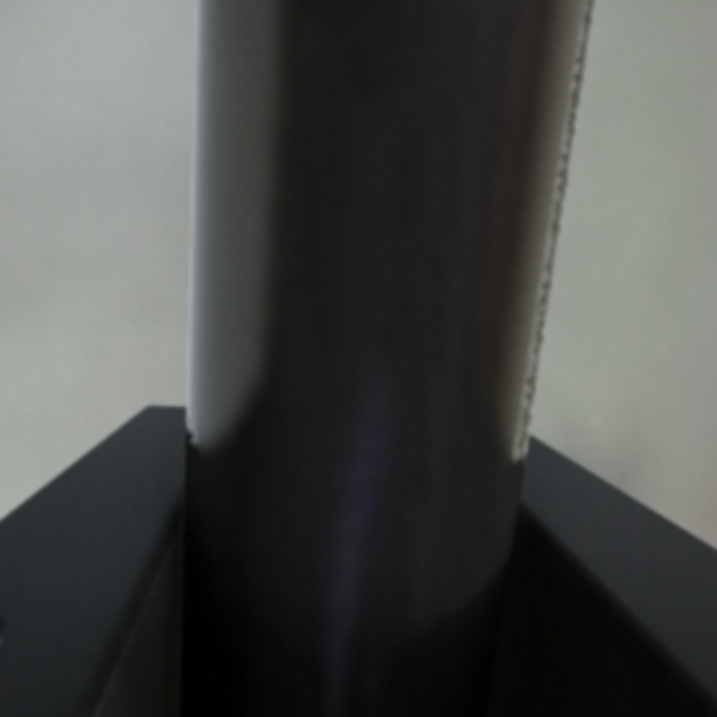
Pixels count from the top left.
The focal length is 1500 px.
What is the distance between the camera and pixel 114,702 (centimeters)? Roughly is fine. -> 7 cm.
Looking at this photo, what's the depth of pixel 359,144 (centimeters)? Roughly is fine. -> 7 cm.
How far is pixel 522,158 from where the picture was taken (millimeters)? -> 68 mm.
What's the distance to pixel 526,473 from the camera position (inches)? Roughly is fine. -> 4 in.
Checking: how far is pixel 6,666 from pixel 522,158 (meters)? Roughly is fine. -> 0.03 m.
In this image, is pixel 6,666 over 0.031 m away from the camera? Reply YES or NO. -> YES.
